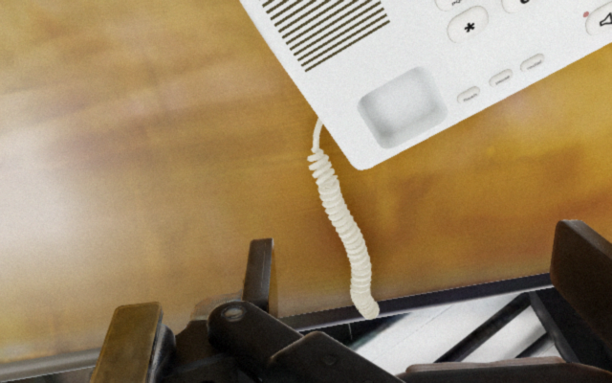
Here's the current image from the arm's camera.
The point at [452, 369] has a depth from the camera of 4 inches.
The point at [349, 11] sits 9 inches from the camera.
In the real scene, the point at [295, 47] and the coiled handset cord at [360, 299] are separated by 7 inches, point to point.
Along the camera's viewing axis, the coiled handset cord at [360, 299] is 14 inches out.
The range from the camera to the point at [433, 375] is 4 inches.
